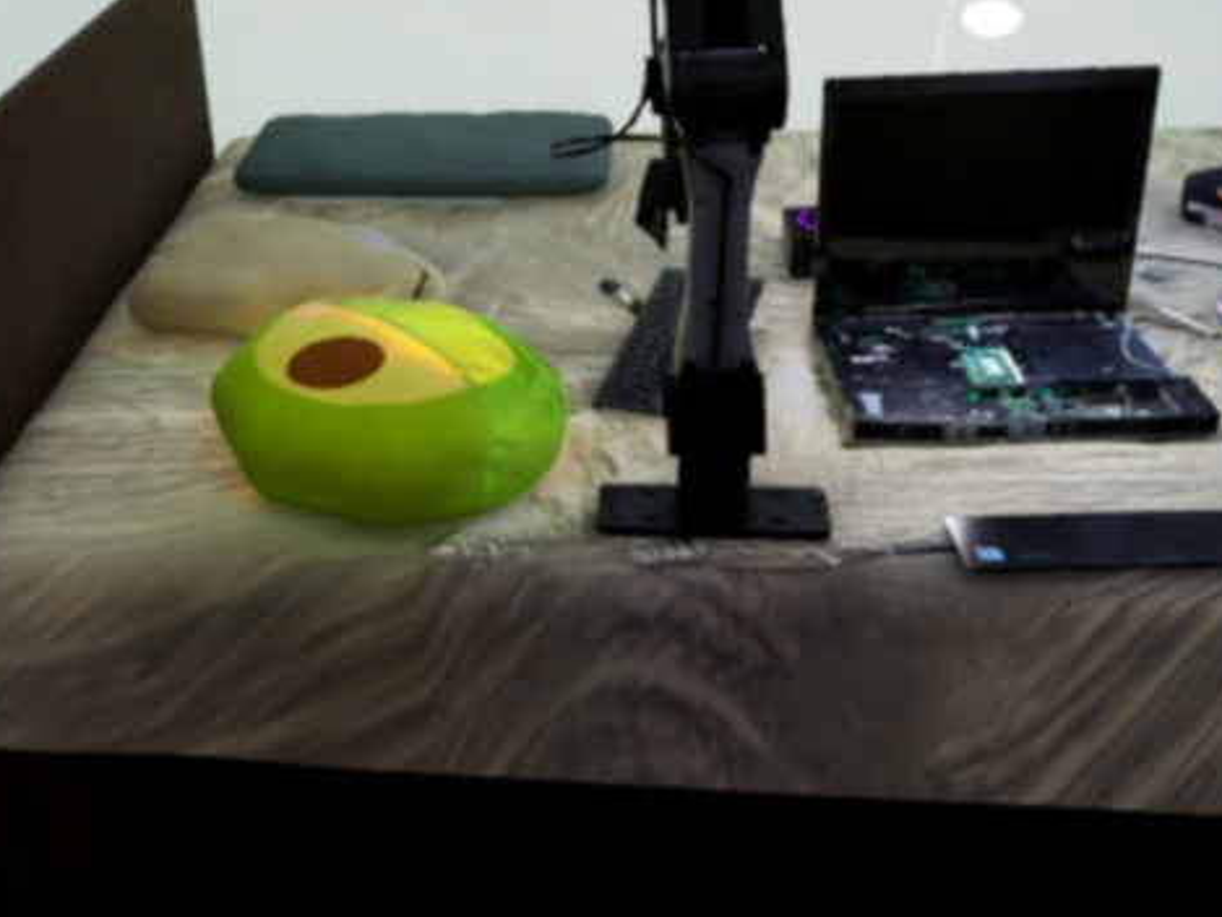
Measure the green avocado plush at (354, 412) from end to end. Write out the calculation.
True size ~ 33.3 cm
Edges: (214, 412), (568, 412)
Size in the image = 568 - 214 = 354 px
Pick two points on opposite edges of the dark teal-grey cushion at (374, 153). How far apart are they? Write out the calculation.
True size ~ 50.8 cm
Edges: (245, 153), (611, 153)
Size in the image = 611 - 245 = 366 px
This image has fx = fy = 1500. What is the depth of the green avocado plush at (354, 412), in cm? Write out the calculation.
Distance from the camera = focal length * true size / size in the image = 1500 * 33.3 / 354 = 141.1 cm
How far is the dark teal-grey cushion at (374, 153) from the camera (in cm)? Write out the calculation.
Distance from the camera = focal length * true size / size in the image = 1500 * 50.8 / 366 = 208.2 cm
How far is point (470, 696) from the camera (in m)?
1.343
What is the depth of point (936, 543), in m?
1.278
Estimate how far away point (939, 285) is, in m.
1.612
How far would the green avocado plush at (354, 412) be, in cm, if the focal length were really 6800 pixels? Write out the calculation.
Distance from the camera = focal length * true size / size in the image = 6800 * 33.3 / 354 = 639.7 cm
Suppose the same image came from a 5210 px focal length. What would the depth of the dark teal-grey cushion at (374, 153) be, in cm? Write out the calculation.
Distance from the camera = focal length * true size / size in the image = 5210 * 50.8 / 366 = 723.1 cm
